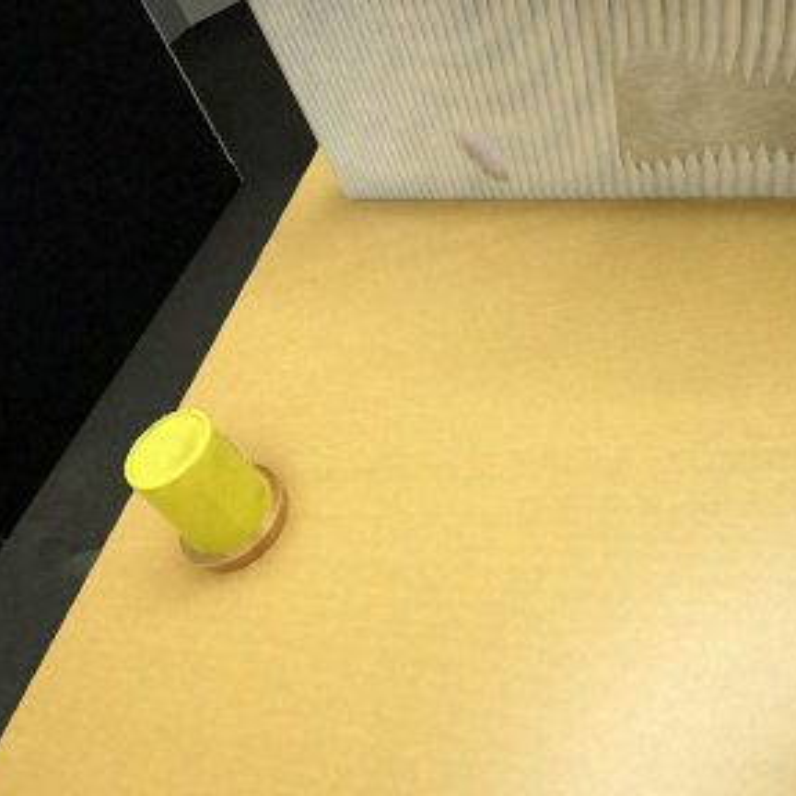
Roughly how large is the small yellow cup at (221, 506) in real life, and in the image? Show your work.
True size: about 7.0 cm
Edges: (146, 431), (267, 552)
Apparent size = sqrt((267 - 146)^2 + (552 - 431)^2) = 171 px
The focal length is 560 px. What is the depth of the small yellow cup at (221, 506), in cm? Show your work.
Distance from the camera = focal length * true size / apparent size = 560 * 7.0 / 171 = 22.9 cm
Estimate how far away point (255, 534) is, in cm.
23.1
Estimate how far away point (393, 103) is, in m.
0.333
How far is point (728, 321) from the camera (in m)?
0.218
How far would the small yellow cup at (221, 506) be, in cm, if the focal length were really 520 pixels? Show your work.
Distance from the camera = focal length * true size / apparent size = 520 * 7.0 / 171 = 21.3 cm
